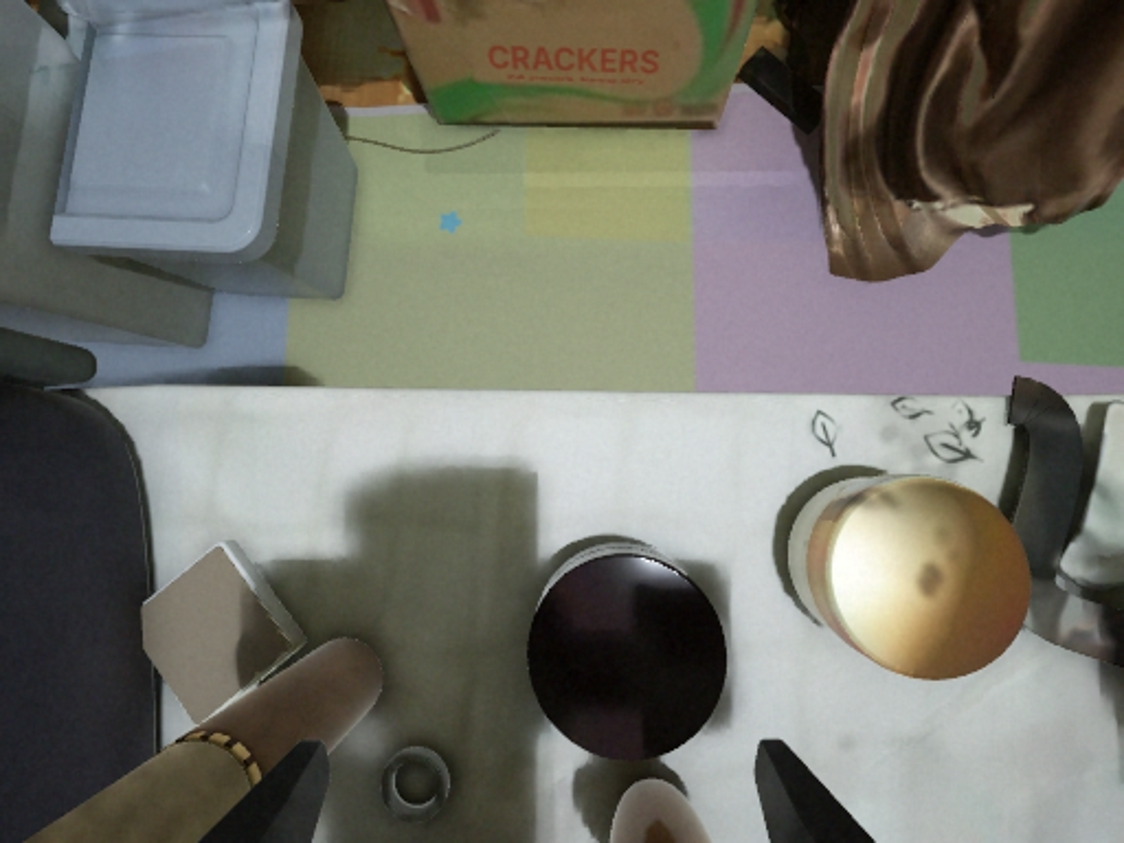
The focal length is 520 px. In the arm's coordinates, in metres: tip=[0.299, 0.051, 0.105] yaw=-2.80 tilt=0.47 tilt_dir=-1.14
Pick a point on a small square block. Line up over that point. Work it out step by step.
Small square block: at (185, 628)
Spot straight below the gripper: (562, 622)
Offset right in the picture ≈ -0.161 m
Offset up in the picture ≈ -0.010 m
Picture right, in the arm's axes = (cos(yaw), sin(yaw)) = (cos(-2.80), sin(-2.80)) = (-0.942, -0.335)
Picture up, in the arm's axes = (-sin(yaw), cos(yaw)) = (0.335, -0.942)
Move = offset right × picture right + offset up × picture up = -0.161 × (-0.942, -0.335) + (-0.010) × (0.335, -0.942) = (0.148, 0.063) m
Target = tip + move = (0.299, 0.051) + (0.148, 0.063) = (0.447, 0.114) m
Length of the move = √(0.148² + 0.063²) = 0.161 m
Already lined up (within 0.02 m)? 0.161 ≥ 0.02, so no
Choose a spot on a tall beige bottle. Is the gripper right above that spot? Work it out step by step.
Tall beige bottle: at (268, 710)
Spot straight below the gripper: (562, 622)
Offset right in the picture ≈ -0.089 m
Offset up in the picture ≈ -0.017 m
Picture right, in the arm's axes = (cos(yaw), sin(yaw)) = (cos(-2.80), sin(-2.80)) = (-0.942, -0.335)
Picture up, in the arm's axes = (-sin(yaw), cos(yaw)) = (0.335, -0.942)
Move = offset right × picture right + offset up × picture up = -0.089 × (-0.942, -0.335) + (-0.017) × (0.335, -0.942) = (0.078, 0.046) m
Target = tip + move = (0.299, 0.051) + (0.078, 0.046) = (0.377, 0.097) m
Length of the move = √(0.078² + 0.046²) = 0.091 m
Lined up (within 0.02 m)? 0.091 ≥ 0.02, so no
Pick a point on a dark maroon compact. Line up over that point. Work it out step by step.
Dark maroon compact: at (624, 697)
Spot straight below the gripper: (562, 622)
Offset right in the picture ≈ 0.023 m
Offset up in the picture ≈ -0.025 m
Picture right, in the arm's axes = (cos(yaw), sin(yaw)) = (cos(-2.80), sin(-2.80)) = (-0.942, -0.335)
Picture up, in the arm's axes = (-sin(yaw), cos(yaw)) = (0.335, -0.942)
Move = offset right × picture right + offset up × picture up = 0.023 × (-0.942, -0.335) + (-0.025) × (0.335, -0.942) = (-0.030, 0.016) m
Target = tip + move = (0.299, 0.051) + (-0.030, 0.016) = (0.269, 0.067) m
Length of the move = √((-0.030)² + 0.016²) = 0.034 m
Already lined up (within 0.02 m)? 0.034 ≥ 0.02, so no
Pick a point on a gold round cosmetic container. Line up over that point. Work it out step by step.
Gold round cosmetic container: at (931, 554)
Spot straight below the gripper: (562, 622)
Offset right in the picture ≈ 0.128 m
Offset up in the picture ≈ 0.027 m
Picture right, in the arm's axes = (cos(yaw), sin(yaw)) = (cos(-2.80), sin(-2.80)) = (-0.942, -0.335)
Picture up, in the arm's axes = (-sin(yaw), cos(yaw)) = (0.335, -0.942)
Move = offset right × picture right + offset up × picture up = 0.128 × (-0.942, -0.335) + 0.027 × (0.335, -0.942) = (-0.112, -0.068) m
Target = tip + move = (0.299, 0.051) + (-0.112, -0.068) = (0.187, -0.017) m
Length of the move = √((-0.112)² + (-0.068)²) = 0.131 m
Already lined up (within 0.02 m)? 0.131 ≥ 0.02, so no
